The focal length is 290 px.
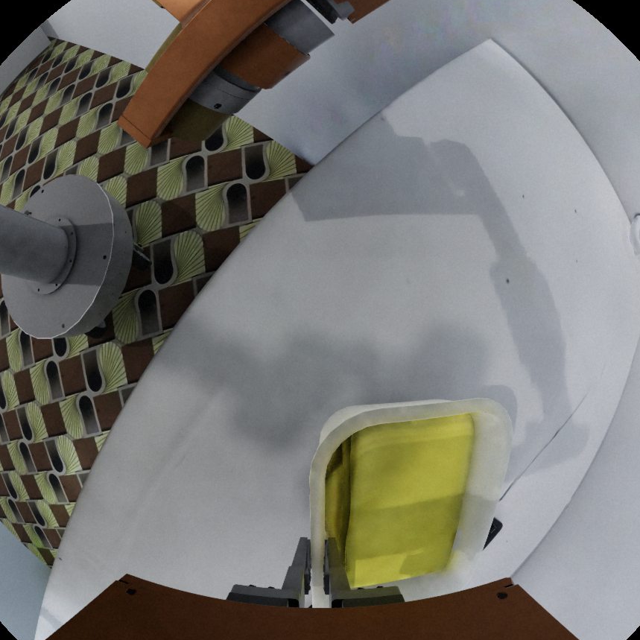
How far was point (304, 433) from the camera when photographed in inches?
8.81

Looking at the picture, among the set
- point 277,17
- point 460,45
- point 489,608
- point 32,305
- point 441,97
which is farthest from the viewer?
point 32,305

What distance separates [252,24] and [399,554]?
1.024ft

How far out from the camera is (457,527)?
0.534 feet

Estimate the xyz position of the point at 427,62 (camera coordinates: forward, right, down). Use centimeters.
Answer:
(42.5, 22.2, -55.1)

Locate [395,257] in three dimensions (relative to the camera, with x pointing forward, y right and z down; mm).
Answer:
(239, 63, -53)

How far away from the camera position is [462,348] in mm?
250

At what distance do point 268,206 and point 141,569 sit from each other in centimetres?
115.1

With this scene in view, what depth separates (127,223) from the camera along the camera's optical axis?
78.1 cm

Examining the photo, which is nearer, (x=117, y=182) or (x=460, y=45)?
(x=460, y=45)

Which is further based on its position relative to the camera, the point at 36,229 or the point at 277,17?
the point at 36,229

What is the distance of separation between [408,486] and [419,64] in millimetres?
735

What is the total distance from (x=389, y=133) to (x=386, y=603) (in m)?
0.335

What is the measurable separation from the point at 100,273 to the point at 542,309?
97.5cm

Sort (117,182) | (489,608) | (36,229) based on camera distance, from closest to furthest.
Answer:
(489,608)
(36,229)
(117,182)

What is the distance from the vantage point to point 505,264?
26.1 centimetres

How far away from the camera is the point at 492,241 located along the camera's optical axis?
0.259m

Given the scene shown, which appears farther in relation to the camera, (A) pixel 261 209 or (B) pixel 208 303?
(A) pixel 261 209

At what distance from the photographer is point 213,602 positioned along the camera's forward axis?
2.48 inches

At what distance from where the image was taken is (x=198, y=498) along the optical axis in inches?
8.13

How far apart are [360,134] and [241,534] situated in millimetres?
387

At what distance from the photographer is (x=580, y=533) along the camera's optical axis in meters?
0.237

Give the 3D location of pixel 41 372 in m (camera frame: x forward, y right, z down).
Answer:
(0.897, -1.282, 0.207)
